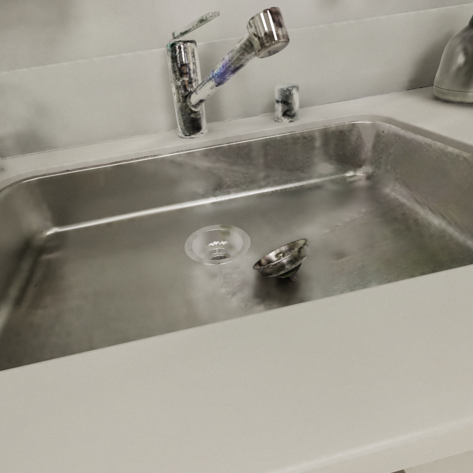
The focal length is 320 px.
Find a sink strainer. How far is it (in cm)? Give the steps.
Pixel: (289, 262)
Edges: (262, 276), (308, 253)
Span in pixels = sqrt((308 - 262)^2 + (276 - 253)^2) = 51 px
Actual span ≈ 7.0 cm
Distance = focal length * actual span / span in pixels = 320 * 7.0 / 51 = 43.9 cm
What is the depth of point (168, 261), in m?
0.52
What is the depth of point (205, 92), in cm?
52.3
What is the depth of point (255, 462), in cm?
15.8
